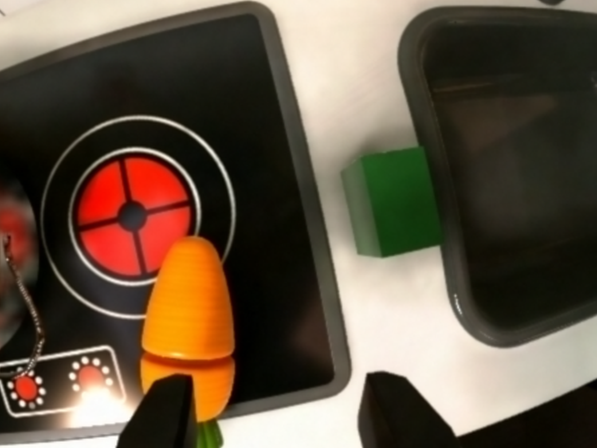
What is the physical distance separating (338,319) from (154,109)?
0.409 feet

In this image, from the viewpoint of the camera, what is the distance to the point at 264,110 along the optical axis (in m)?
0.188

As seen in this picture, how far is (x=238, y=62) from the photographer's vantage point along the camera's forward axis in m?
0.187

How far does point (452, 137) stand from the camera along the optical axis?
0.267 meters

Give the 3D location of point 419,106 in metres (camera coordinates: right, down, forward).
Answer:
(0.058, -0.056, 0.196)

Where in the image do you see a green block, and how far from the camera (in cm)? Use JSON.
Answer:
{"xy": [408, 223], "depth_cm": 16.0}

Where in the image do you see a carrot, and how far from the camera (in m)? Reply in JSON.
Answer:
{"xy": [185, 314], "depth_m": 0.147}

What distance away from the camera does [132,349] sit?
0.580ft

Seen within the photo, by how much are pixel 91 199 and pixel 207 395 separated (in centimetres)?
9.9

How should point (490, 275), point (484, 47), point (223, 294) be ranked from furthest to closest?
point (490, 275)
point (484, 47)
point (223, 294)

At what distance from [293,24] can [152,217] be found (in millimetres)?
113

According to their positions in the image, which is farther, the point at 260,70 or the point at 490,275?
the point at 490,275

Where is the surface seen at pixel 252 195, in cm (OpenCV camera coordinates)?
(-1.9, -1.2, 18.6)

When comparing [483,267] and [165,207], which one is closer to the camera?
[165,207]

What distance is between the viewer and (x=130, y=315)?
0.582ft

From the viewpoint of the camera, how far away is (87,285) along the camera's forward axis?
0.175m

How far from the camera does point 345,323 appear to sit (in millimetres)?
193

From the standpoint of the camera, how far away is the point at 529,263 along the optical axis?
0.267 m

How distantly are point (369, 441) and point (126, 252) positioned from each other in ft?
0.415
